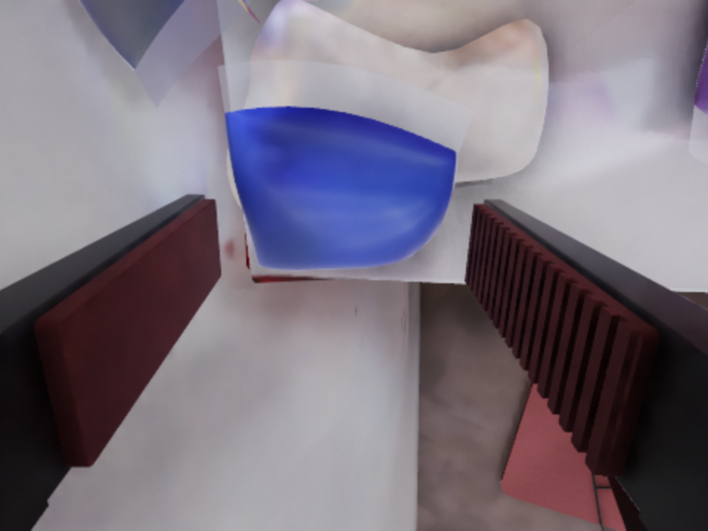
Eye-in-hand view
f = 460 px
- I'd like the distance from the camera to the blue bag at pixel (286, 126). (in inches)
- 4.0 in.
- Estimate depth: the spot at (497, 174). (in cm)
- 13.0 cm.
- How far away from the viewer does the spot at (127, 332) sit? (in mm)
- 69 mm.
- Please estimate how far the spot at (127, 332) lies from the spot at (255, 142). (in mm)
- 52 mm.
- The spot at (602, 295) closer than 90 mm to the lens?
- Yes.
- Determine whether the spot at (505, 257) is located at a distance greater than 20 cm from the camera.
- No.
